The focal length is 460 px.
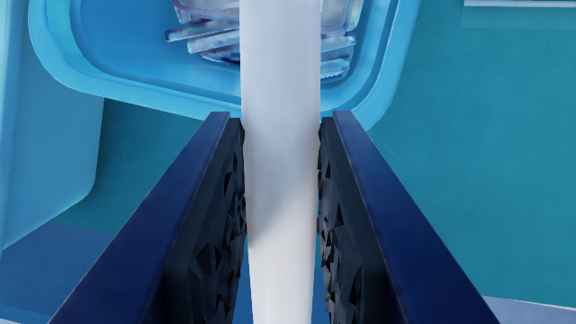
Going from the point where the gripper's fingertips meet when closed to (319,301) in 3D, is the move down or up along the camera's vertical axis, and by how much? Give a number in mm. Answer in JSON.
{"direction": "down", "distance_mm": 111}

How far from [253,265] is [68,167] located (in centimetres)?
23.8

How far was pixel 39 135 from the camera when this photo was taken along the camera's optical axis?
24.8 cm

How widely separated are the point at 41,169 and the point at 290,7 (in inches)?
8.83

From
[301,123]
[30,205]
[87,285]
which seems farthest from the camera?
[30,205]

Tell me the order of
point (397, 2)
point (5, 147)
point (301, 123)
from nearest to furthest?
point (301, 123) < point (397, 2) < point (5, 147)

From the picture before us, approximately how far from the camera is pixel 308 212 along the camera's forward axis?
0.086 metres

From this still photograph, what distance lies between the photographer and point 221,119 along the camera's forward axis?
82mm

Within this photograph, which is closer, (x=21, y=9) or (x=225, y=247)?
(x=225, y=247)

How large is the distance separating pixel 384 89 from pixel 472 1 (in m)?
0.133

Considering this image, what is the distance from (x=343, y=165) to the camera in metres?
0.063

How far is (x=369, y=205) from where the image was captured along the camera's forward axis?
0.050 metres

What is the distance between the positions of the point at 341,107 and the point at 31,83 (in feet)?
0.519

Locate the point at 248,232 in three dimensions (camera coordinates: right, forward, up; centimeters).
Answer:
(-0.8, 8.8, -1.4)

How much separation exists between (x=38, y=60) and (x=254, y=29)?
0.197 metres

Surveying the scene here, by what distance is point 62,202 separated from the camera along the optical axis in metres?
0.288

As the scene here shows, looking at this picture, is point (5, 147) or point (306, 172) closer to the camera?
point (306, 172)

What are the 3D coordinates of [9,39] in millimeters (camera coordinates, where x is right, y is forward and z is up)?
(-121, 200, 53)

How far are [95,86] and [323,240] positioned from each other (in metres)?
0.157

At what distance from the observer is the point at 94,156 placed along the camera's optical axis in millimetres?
318

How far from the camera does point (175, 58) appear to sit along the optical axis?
10.88 inches

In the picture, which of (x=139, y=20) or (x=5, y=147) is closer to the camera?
(x=5, y=147)

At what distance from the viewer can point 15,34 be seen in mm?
202

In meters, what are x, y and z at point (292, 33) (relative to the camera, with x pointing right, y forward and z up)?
(0.001, 0.083, 0.023)

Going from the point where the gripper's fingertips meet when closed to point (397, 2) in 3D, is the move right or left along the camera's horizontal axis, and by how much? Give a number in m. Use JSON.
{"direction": "right", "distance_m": 0.046}

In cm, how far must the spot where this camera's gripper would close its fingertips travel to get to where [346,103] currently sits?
11.3

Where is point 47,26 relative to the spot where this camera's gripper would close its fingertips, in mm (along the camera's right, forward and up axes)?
(-104, 109, 62)
